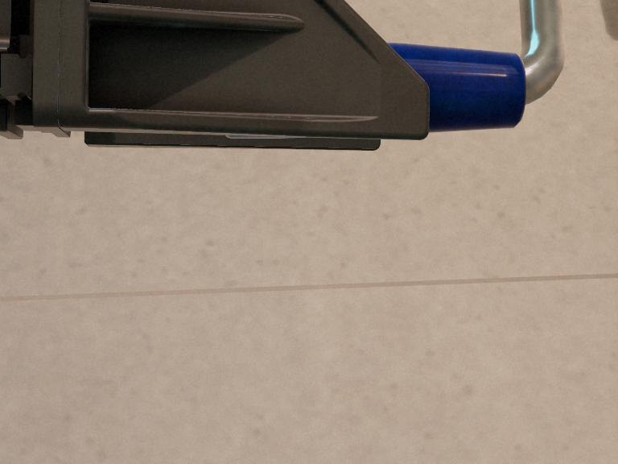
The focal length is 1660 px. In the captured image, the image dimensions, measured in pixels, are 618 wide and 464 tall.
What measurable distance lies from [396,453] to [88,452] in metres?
0.15

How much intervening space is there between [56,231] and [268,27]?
569 mm

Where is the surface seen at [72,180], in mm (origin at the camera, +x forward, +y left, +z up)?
(929, 133, 29)

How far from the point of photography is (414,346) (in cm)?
87.4

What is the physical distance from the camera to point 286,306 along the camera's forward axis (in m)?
0.89

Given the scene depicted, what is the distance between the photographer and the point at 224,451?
831 mm

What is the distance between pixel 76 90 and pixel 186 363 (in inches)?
21.09

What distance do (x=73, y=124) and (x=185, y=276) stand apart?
0.56 m

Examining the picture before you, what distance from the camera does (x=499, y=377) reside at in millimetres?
865

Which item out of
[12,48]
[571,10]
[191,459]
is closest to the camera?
[12,48]

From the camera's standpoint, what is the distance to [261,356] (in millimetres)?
865

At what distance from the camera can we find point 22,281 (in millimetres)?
886

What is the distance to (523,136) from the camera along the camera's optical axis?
965 mm

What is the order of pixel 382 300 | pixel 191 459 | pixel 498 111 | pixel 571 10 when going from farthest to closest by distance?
pixel 571 10
pixel 382 300
pixel 191 459
pixel 498 111

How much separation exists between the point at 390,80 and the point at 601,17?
2.273ft

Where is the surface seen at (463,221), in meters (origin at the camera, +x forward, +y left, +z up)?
(0.925, -0.086, 0.006)

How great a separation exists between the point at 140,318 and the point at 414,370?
0.482 feet

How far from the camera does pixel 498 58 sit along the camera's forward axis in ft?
1.31

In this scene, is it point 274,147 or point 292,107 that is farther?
point 274,147

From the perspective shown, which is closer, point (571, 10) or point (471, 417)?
point (471, 417)

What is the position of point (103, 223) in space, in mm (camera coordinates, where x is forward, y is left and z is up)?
(912, 113, 5)

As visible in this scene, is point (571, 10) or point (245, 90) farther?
point (571, 10)

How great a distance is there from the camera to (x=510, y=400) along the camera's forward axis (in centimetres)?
85.7
